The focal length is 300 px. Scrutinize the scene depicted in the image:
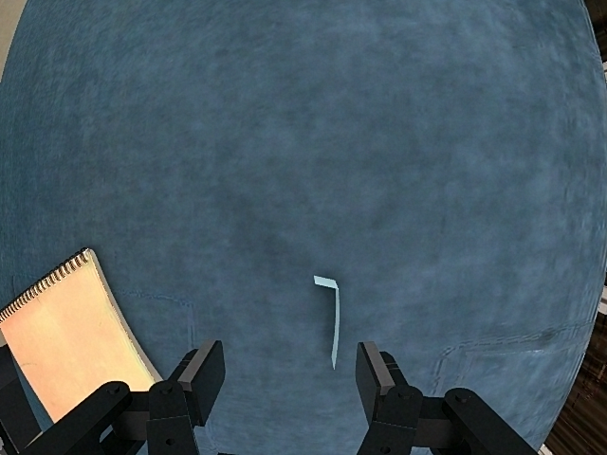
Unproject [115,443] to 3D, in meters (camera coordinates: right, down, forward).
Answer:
(-0.065, 0.075, 0.068)

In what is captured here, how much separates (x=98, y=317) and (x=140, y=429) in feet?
0.558

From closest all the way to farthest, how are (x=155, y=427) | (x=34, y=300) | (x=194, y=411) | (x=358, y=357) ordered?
(x=155, y=427) < (x=194, y=411) < (x=358, y=357) < (x=34, y=300)

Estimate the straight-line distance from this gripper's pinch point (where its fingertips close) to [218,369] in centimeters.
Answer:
3.2

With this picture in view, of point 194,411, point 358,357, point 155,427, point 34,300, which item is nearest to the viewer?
point 155,427

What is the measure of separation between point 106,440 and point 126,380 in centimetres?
16.9

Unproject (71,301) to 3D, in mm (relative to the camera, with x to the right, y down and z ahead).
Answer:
(-201, 65, 196)

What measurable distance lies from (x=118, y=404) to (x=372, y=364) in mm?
91

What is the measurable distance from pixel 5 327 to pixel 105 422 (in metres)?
0.321

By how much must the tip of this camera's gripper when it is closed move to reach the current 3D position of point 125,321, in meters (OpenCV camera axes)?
(-0.140, 0.017, 0.081)

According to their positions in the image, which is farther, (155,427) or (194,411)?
(194,411)

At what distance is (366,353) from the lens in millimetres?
111

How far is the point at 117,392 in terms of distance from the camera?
0.073m

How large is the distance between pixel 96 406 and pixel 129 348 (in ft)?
0.527

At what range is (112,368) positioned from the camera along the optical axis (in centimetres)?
20.1

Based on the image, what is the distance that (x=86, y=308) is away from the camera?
0.196 meters

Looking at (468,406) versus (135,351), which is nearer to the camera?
(468,406)

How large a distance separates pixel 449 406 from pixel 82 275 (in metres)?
0.256

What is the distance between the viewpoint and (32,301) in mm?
196

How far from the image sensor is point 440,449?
7.2cm

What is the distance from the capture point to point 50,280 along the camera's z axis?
0.191 meters

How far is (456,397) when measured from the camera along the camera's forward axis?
7.3 centimetres

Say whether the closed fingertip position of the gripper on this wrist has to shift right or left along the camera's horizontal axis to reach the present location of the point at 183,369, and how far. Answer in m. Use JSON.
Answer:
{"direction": "left", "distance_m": 0.041}

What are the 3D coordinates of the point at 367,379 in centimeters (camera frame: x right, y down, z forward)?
(2.5, 5.9, 10.2)

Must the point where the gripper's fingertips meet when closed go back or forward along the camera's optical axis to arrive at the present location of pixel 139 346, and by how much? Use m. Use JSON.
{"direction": "forward", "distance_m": 0.083}

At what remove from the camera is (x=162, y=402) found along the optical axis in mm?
74

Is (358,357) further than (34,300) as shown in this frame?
No
